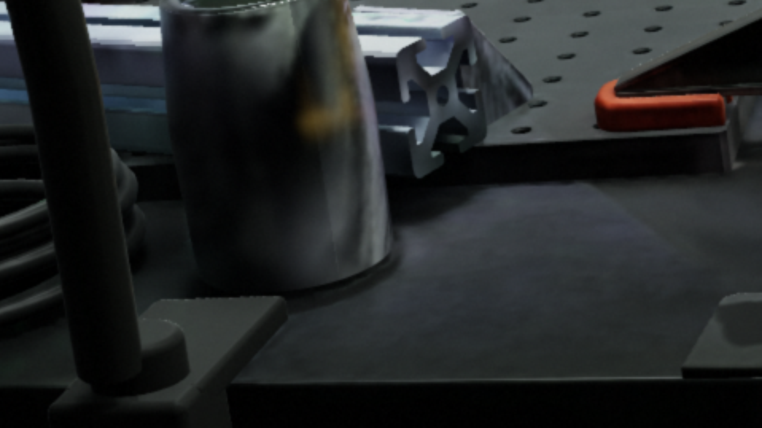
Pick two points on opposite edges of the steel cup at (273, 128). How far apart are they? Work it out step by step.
Real size ≈ 5.9 cm
Endpoints: (172, 145), (376, 111)
Size in the image = √((376 − 172)² + (145 − 111)²) = 207 px
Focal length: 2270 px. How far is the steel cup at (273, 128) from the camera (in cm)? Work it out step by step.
Distance = focal length × real size / size in the image = 2270 × 5.9 / 207 = 64.7 cm
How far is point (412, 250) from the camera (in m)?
0.652
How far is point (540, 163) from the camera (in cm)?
68.5
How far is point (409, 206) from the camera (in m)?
0.689
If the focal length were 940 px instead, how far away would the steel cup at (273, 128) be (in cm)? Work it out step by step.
Distance = focal length × real size / size in the image = 940 × 5.9 / 207 = 26.8 cm
